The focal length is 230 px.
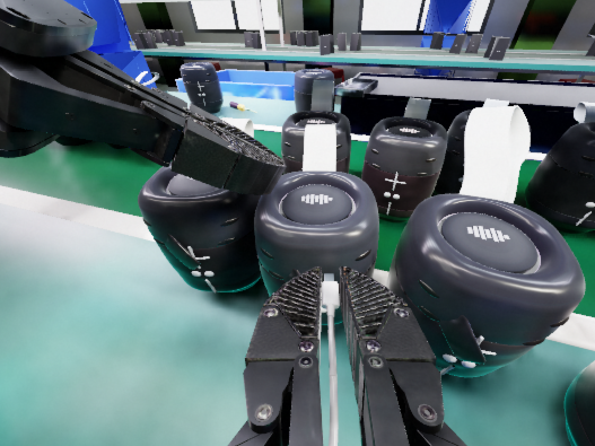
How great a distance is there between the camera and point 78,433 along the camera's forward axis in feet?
0.686

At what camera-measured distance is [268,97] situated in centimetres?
103.3

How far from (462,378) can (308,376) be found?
0.225 m

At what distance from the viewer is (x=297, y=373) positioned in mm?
70

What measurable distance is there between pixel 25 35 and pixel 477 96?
791 mm

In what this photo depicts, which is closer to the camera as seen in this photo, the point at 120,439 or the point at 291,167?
the point at 120,439

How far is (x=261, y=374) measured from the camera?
0.072m

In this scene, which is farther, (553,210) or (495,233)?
(553,210)

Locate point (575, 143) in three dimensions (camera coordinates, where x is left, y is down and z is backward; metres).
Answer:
(-0.378, -0.107, -0.278)

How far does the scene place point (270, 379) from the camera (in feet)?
0.228

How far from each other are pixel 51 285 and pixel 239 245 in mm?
284

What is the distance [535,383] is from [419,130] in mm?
313

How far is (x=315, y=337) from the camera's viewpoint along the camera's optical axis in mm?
84

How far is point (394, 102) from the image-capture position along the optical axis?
58.5cm

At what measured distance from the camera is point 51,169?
603 millimetres

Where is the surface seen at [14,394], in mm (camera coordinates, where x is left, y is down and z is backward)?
(253, 156, -238)

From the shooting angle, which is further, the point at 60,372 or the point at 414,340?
the point at 60,372
